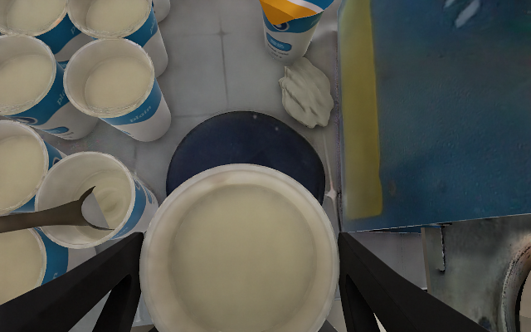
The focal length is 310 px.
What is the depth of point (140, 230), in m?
0.28
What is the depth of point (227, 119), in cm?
30.0
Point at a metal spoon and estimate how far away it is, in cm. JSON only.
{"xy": [77, 215], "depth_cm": 24.1}
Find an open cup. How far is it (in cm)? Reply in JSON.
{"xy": [91, 85], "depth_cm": 26.5}
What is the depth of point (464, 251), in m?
0.18
